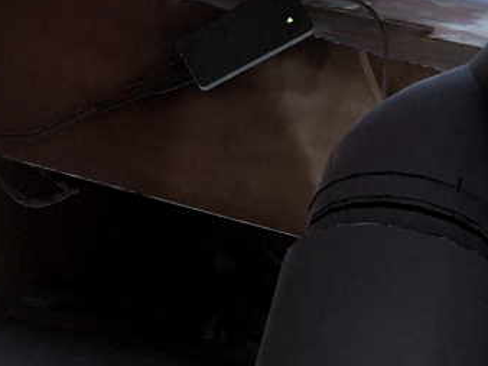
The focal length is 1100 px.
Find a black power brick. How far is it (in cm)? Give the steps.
Pixel: (256, 28)
Edges: (131, 101), (301, 3)
Size in the image = sqrt((301 - 131)**2 + (101 - 3)**2) = 196 px
Real size ~ 14.2 cm
Distance = focal length * real size / size in the image = 1100 * 14.2 / 196 = 79.7 cm
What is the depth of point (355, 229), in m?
0.362
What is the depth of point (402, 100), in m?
0.406
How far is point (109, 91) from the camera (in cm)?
80.5
